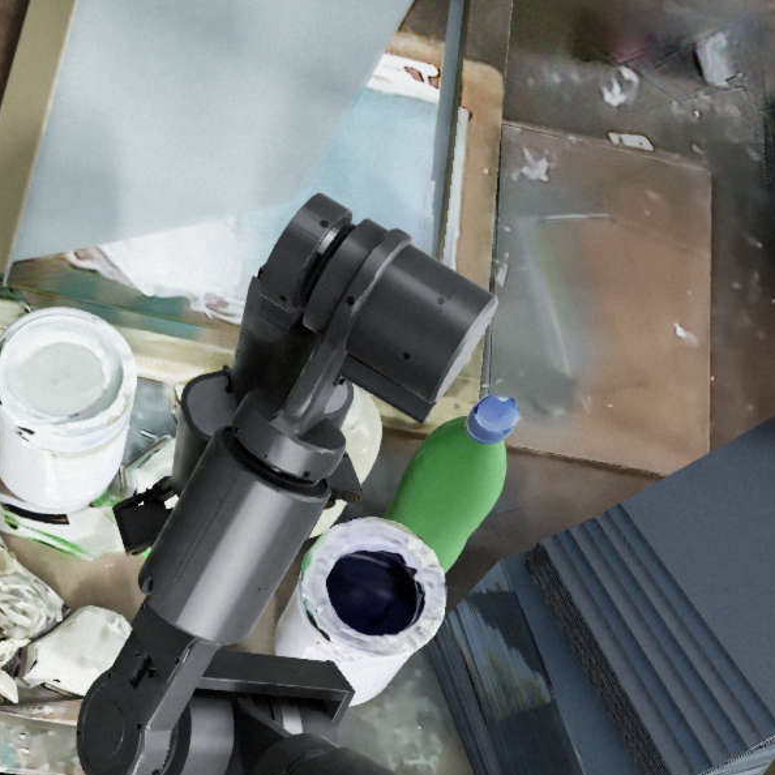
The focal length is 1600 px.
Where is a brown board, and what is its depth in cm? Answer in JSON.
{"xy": [621, 302], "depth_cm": 153.9}
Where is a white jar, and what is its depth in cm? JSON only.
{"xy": [76, 465], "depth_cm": 126.3}
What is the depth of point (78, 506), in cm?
135.8
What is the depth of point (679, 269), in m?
1.568
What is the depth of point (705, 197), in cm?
161.3
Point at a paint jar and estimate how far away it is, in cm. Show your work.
Pixel: (346, 595)
Edge pixels: (302, 564), (422, 646)
Size in pixels = √((422 − 302)² + (646 − 564)²) = 145 px
Physical size ≈ 10.8 cm
Depth = focal length × physical size / size in pixels = 1600 × 10.8 / 145 = 119.2 cm
